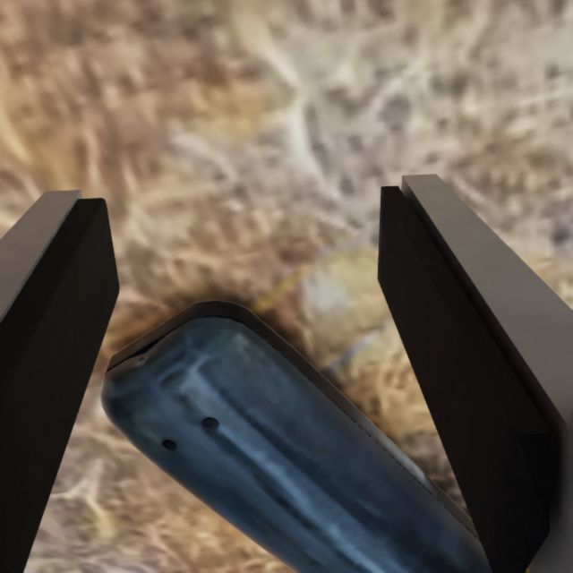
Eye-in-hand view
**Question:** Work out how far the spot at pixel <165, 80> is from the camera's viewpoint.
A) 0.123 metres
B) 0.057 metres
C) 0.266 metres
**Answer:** A)

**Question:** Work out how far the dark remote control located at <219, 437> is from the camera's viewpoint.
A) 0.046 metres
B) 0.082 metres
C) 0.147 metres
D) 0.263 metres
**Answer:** C)

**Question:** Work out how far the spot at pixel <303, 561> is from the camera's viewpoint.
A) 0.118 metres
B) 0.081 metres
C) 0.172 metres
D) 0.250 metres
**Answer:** C)

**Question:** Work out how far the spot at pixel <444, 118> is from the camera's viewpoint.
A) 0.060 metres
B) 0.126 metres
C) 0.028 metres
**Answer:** B)

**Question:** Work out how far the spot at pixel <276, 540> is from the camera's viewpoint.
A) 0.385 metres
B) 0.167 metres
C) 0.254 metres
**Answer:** B)

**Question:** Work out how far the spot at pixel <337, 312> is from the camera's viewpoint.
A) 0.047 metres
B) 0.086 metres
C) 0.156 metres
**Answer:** C)

